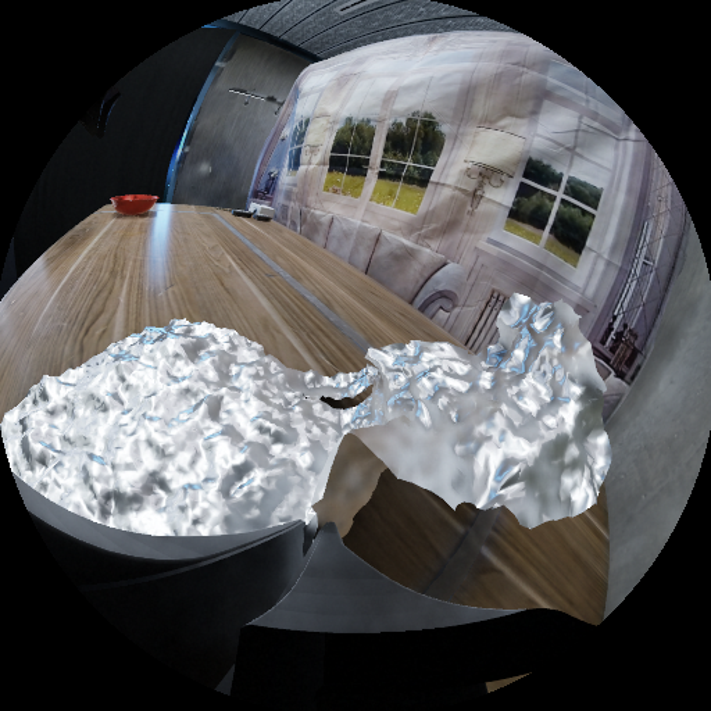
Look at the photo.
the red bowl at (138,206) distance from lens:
42.1 cm
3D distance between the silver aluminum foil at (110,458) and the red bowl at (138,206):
76.0 cm
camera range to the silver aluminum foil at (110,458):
7.5 cm
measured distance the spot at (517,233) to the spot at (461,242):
12.3 cm
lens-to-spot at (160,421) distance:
10.6 cm
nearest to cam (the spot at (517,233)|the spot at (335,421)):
The spot at (335,421)
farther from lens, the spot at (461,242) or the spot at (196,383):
The spot at (461,242)
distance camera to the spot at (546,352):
7.7 cm
